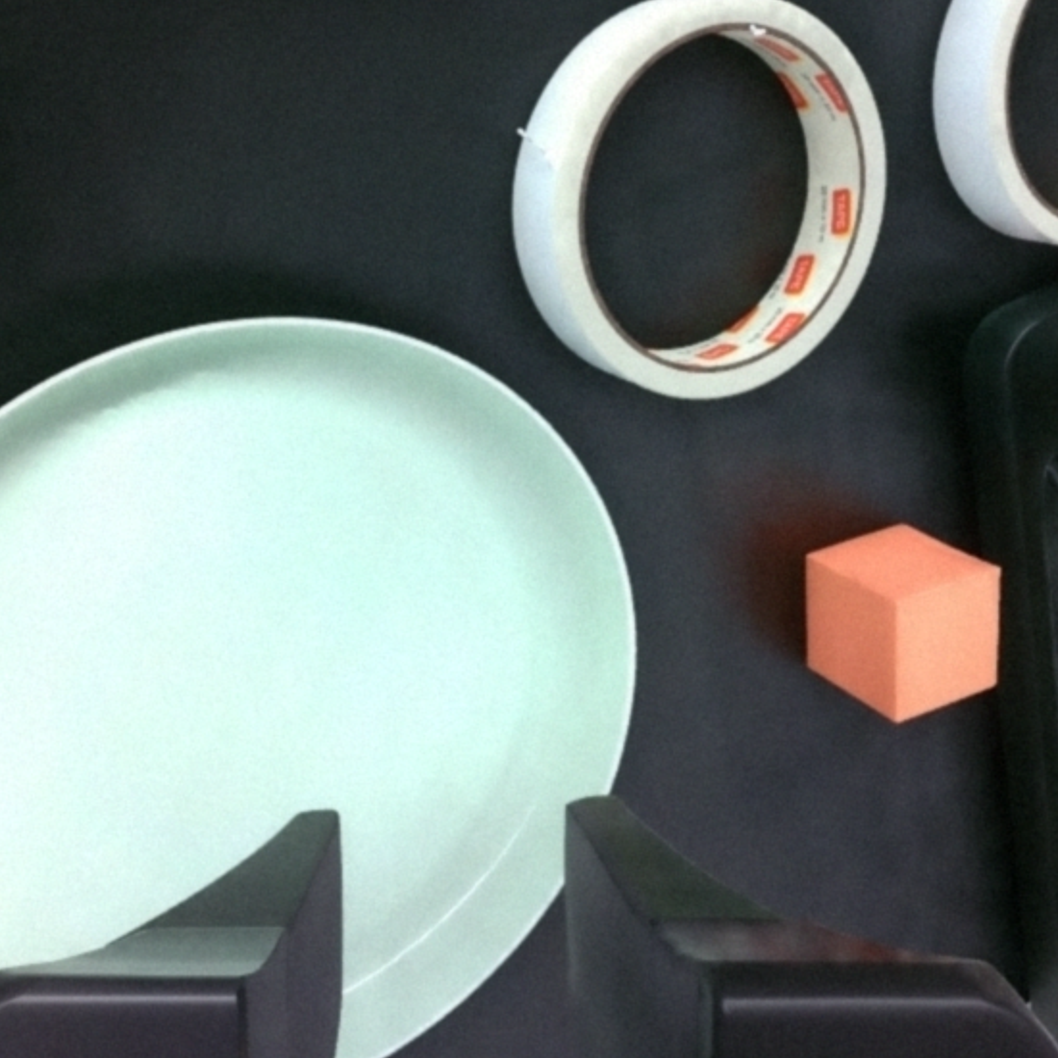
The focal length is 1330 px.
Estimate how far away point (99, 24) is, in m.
0.25
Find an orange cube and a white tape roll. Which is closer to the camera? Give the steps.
Orange cube: at (889, 631), depth ≈ 33.6 cm
White tape roll: at (558, 168), depth ≈ 28.0 cm
Compare the depths: 28.0 < 33.6
Closer: white tape roll
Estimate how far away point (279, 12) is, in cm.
26.7
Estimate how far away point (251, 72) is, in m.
0.27
